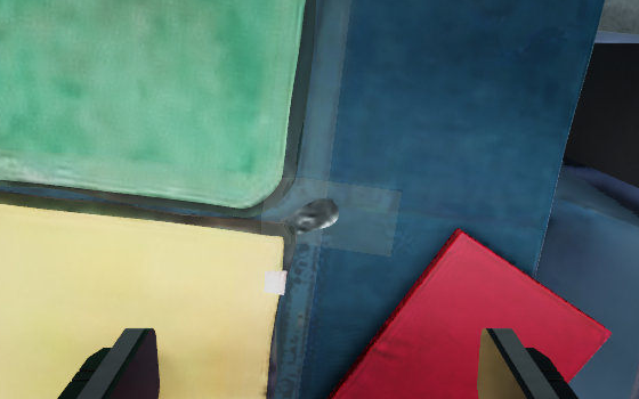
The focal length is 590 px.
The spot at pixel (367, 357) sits 18.6 in from the camera.
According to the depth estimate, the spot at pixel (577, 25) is 16.5 in from the camera.
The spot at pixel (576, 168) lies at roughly 33.6 in from the camera.
